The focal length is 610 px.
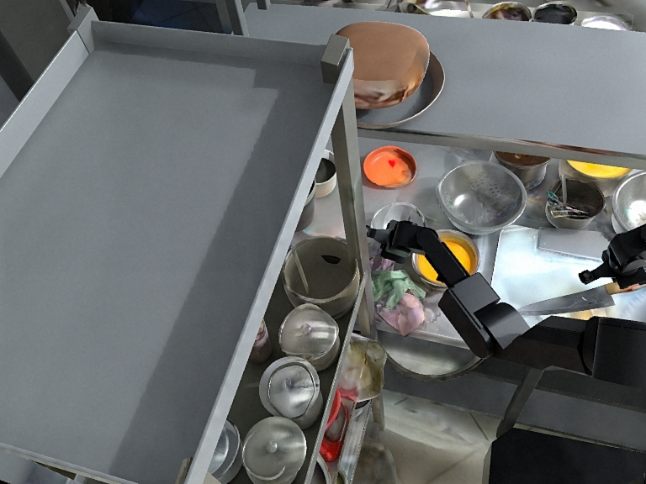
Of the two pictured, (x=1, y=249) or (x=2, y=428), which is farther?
(x=1, y=249)

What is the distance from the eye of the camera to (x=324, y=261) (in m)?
1.322

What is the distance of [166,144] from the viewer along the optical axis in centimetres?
79.0

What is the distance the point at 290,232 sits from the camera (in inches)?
26.81

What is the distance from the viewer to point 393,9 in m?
2.304

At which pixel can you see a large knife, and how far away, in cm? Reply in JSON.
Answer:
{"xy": [590, 297], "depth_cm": 151.1}

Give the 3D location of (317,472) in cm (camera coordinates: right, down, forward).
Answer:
(-1.2, 51.4, 135.2)

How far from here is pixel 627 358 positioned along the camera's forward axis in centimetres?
96.2

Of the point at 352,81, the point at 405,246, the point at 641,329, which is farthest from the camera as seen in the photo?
the point at 405,246

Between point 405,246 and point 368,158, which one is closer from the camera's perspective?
point 405,246

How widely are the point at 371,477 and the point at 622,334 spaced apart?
1.159 metres

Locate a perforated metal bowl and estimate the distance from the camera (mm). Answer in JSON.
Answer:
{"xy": [489, 202], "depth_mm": 1740}

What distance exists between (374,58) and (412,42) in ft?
0.278

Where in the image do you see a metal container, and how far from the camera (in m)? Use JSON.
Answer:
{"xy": [308, 322], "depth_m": 1.157}

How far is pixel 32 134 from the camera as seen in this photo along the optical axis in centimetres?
82.5

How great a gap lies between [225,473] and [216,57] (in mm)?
684

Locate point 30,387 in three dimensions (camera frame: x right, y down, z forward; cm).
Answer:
(-29.7, 14.8, 61.7)

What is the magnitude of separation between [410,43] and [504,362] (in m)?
1.052

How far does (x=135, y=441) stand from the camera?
576 millimetres

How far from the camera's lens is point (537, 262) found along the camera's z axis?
159.0cm
